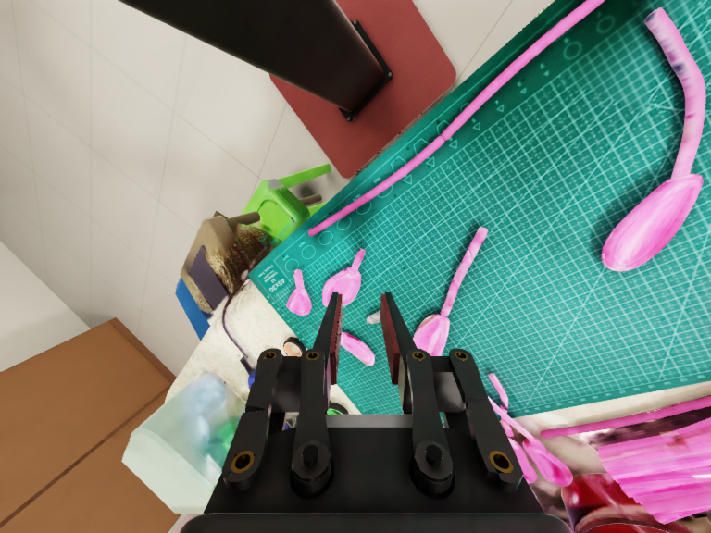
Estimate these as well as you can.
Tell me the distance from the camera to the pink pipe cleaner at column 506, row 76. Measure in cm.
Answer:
I'd say 16.1 cm.
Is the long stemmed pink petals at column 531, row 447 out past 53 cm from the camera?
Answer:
No.
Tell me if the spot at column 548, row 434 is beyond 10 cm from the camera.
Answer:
Yes.
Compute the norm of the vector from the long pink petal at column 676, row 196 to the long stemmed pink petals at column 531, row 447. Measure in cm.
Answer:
Roughly 25.7 cm.
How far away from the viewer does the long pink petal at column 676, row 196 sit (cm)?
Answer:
15.5 cm, roughly.
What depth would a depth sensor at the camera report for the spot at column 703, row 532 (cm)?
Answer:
It's roughly 24.9 cm from the lens.
